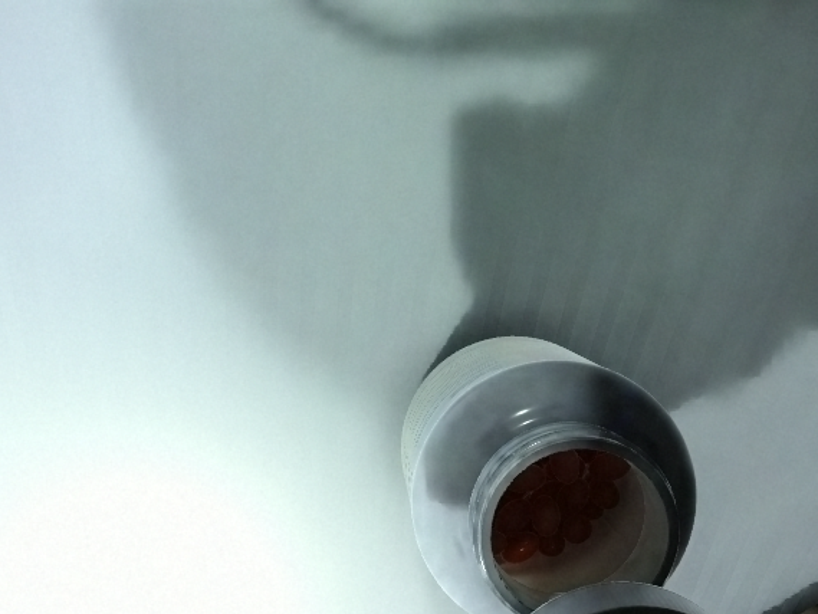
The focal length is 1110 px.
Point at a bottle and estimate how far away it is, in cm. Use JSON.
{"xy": [549, 501], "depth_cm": 26.7}
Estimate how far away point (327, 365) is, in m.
0.284
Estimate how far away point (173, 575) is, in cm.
29.4
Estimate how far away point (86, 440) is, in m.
0.288
